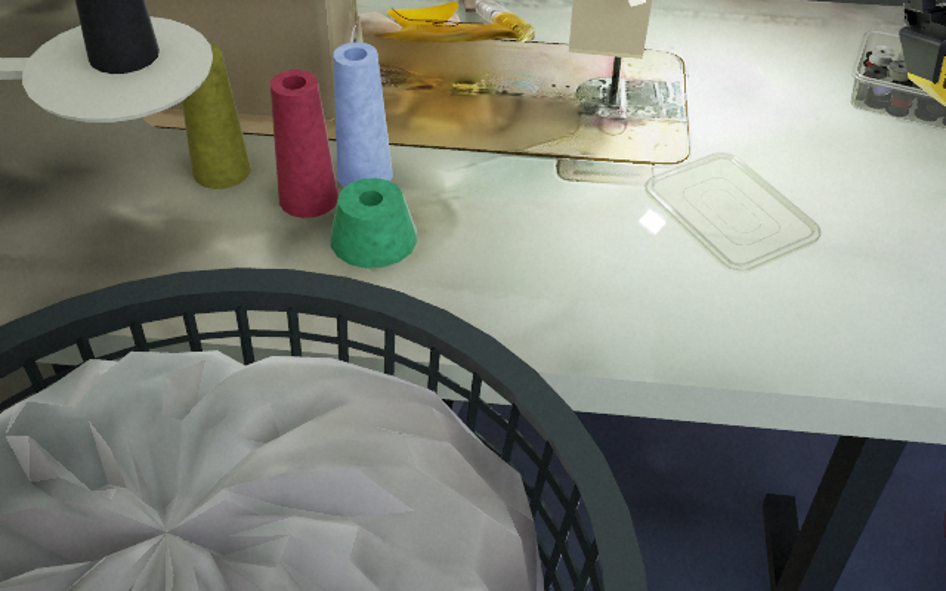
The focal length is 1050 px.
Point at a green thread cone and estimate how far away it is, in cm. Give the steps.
Location: (374, 243)
Edge pixels: (373, 179), (373, 267)
Size in the image = 267 - 179 = 88 px
Physical size ≈ 6.8 cm
Distance = focal length × physical size / size in the image = 1050 × 6.8 / 88 = 81.1 cm
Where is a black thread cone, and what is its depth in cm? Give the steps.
Location: (123, 27)
Edge pixels: (84, 40), (151, 25)
Size in the image = √((151 - 84)² + (40 - 25)²) = 69 px
Physical size ≈ 4.1 cm
Distance = focal length × physical size / size in the image = 1050 × 4.1 / 69 = 62.4 cm
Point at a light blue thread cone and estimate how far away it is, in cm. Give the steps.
Location: (358, 80)
Edge pixels: (335, 116), (384, 111)
Size in the image = √((384 - 335)² + (116 - 111)²) = 49 px
Physical size ≈ 3.8 cm
Distance = focal length × physical size / size in the image = 1050 × 3.8 / 49 = 81.4 cm
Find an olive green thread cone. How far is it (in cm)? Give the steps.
Location: (203, 115)
Edge pixels: (184, 124), (237, 111)
Size in the image = √((237 - 184)² + (124 - 111)²) = 55 px
Physical size ≈ 4.2 cm
Distance = focal length × physical size / size in the image = 1050 × 4.2 / 55 = 80.2 cm
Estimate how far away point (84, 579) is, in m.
0.431
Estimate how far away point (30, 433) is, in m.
0.485
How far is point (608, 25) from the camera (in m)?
0.853
